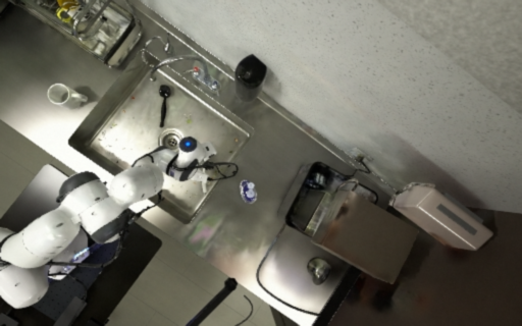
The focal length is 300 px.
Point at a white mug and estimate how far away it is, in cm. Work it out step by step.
Position in the image: (63, 97)
Edges: (61, 106), (70, 88)
Apparent span = sqrt((70 - 61)^2 + (106 - 88)^2) = 20 px
Physical span: about 8.1 cm
Depth = focal length * physical span / apparent span = 300 * 8.1 / 20 = 121.5 cm
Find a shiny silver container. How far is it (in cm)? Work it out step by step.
Position in the image: (318, 268)
Edges: (312, 275), (326, 261)
Apparent span = sqrt((326 - 312)^2 + (275 - 261)^2) = 20 px
Physical span: about 8.7 cm
Depth = focal length * physical span / apparent span = 300 * 8.7 / 20 = 130.5 cm
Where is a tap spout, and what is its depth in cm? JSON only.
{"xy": [191, 56], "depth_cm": 107.1}
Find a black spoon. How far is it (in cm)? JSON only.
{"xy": [164, 89], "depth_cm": 149.2}
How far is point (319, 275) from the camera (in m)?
1.30
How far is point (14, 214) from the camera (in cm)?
124.5
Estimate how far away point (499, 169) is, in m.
0.71
